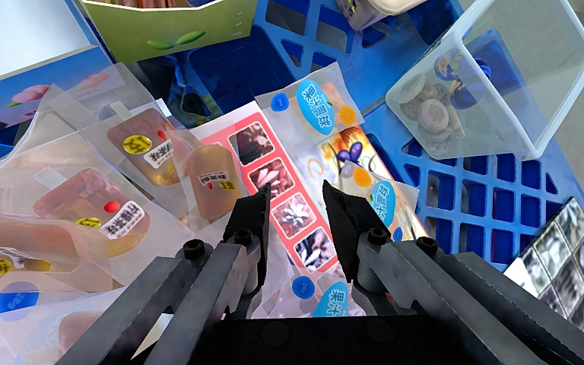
Prompt: Depth to the green cardboard tray @ (119, 26), please. Reply in plain English.
Response: Approximately 7 inches.

Prompt: Taking depth into account, what's the distance between the spot at (379, 289) and the green cardboard tray @ (119, 26)? Reply in plain English.
Response: Just about 10 inches.

Prompt: How much distance separates the camera from the jelly lolly packet @ (210, 187)? Reply in plain English.
Response: I'd estimate 7 inches.

Prompt: Identify whichever of the spot at (267, 136) and the spot at (131, 151) lies farther from the camera. Reply in plain English.
Response: The spot at (267, 136) is further.

Prompt: I'd like the distance from the camera to the spot at (151, 56). Reply in plain English.
Response: 9 inches from the camera.

